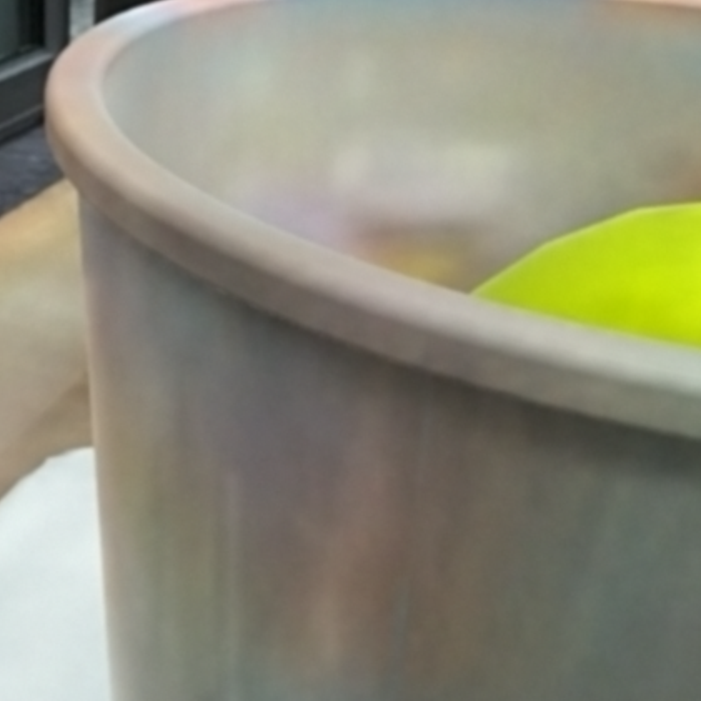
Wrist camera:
please estimate depth for point 698,142
(Unit: centimetres) Roughly is fine. Answer: 14cm
How far is point 520,272 from me, looking through this camera in centimetres? Roughly is fine. Answer: 11cm
Find the depth of point 480,505. (Unit: centimetres) Roughly is fine. Answer: 7cm
Tell me which of point 127,202 and point 17,507 is more distant from the lens. Answer: point 17,507
How far into the scene is point 580,665, counting from the camera in centimetres? Roughly is fine. Answer: 7cm
For the log: distance between point 698,142 and point 127,202 in centimetres? Roughly is fine. Answer: 9cm
Less than 30cm between the lens and point 377,159? Reply YES or NO. Answer: YES
